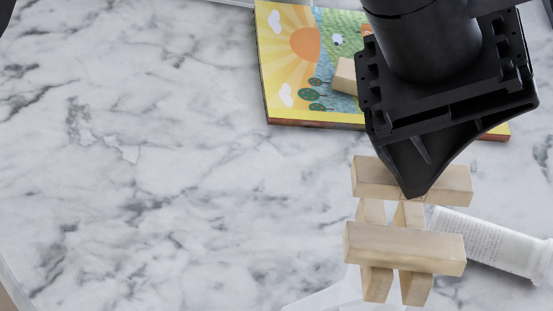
* **length (the wooden block at column 355, row 242):** 8 cm
* **the wooden block at column 355, row 242 aperture needed:** 3 cm
